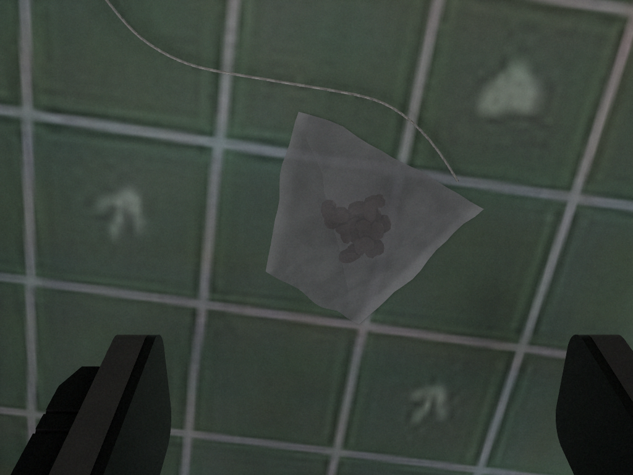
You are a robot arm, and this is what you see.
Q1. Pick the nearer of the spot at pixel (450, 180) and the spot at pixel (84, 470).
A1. The spot at pixel (84, 470)

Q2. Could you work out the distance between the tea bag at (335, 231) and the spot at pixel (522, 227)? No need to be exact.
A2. 6 centimeters

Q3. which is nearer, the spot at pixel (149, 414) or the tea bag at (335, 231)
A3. The spot at pixel (149, 414)

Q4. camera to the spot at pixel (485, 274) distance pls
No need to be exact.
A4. 20 centimeters

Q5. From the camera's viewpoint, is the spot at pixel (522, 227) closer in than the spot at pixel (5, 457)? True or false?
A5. True

